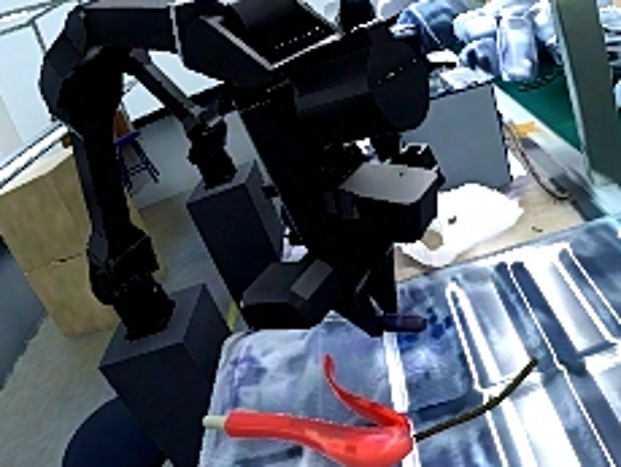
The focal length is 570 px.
How far into the scene is pixel (460,163), counting from the camera?
=> Roughly 0.724 metres from the viewpoint.
Which is farther from the spot the photo was taken from, pixel (584,125) or pixel (201,133)?
=> The more distant is pixel (201,133).
Tell me how far into the scene the stool at (120,441) sits, measured from the camera.
=> Roughly 1.083 metres.
How far off is pixel (460,163) from the stool at (120,441)?
=> roughly 0.859 metres
